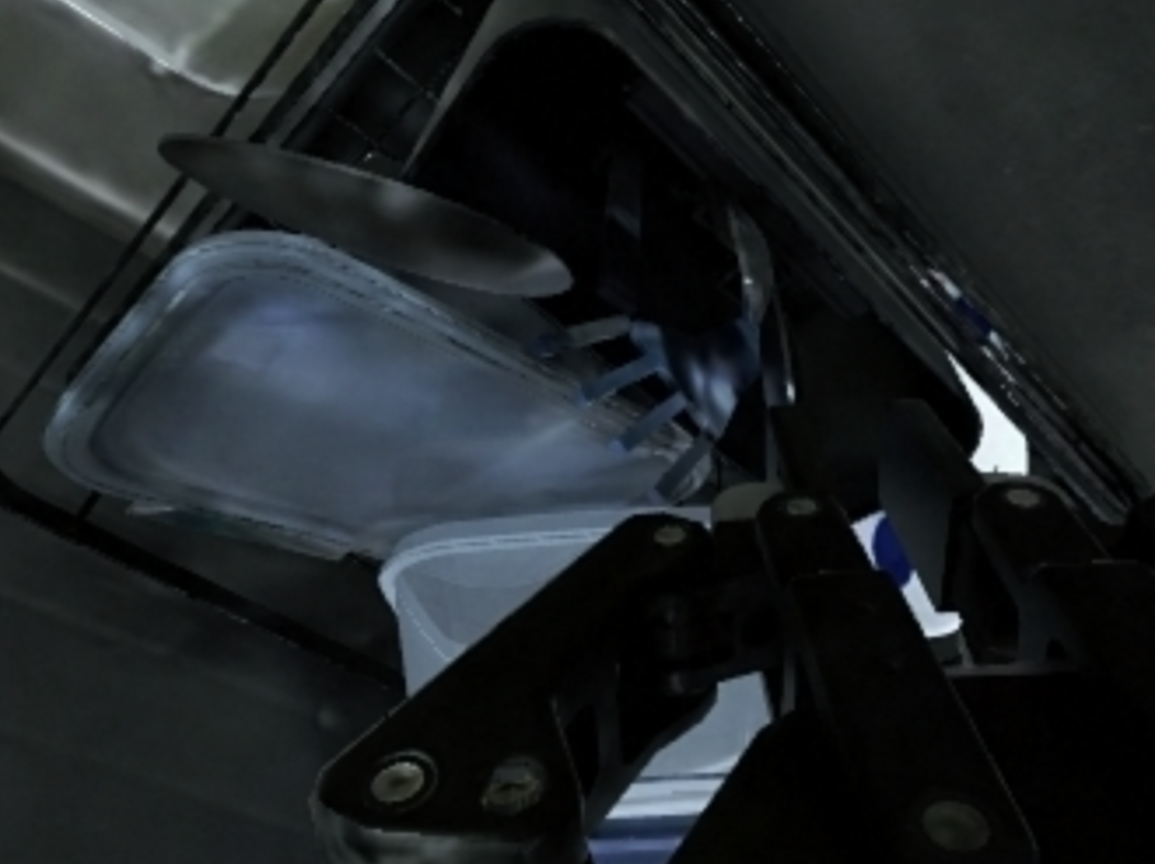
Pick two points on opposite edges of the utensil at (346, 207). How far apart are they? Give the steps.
Actual span ≈ 7.2 cm
Opposite edges: (158, 145), (572, 283)
Span in pixels = sqrt((572 - 158)^2 + (283 - 145)^2) = 436 px
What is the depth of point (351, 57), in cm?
28.1
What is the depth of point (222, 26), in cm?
38.0
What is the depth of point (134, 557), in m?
0.366
